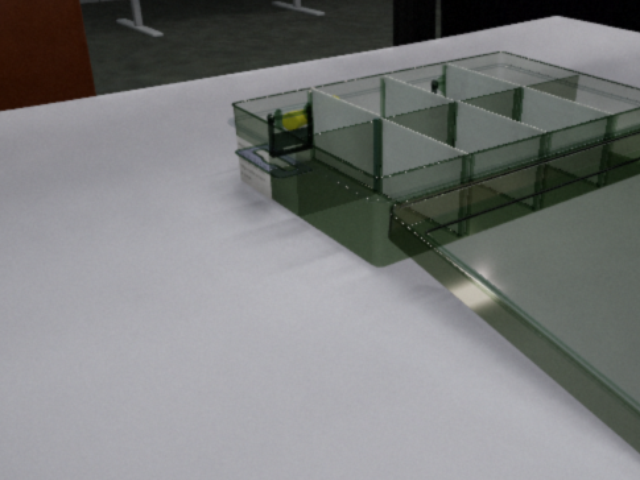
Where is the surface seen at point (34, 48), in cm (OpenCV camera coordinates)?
(-22.7, -15.4, 59.9)

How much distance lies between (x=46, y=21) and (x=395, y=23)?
53.52 inches

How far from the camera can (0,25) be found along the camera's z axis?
58.0 cm

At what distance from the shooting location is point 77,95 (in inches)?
24.85

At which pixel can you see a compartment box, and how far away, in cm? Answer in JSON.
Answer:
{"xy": [606, 249], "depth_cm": 27.5}

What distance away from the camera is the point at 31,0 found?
585 mm

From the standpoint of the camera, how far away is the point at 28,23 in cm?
59.0

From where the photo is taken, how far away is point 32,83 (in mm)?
608

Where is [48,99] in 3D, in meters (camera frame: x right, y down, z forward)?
(-0.223, -0.117, 0.620)

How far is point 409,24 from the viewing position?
179.0 centimetres

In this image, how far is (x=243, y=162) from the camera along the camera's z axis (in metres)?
0.378

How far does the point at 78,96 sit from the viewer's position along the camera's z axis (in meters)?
0.632
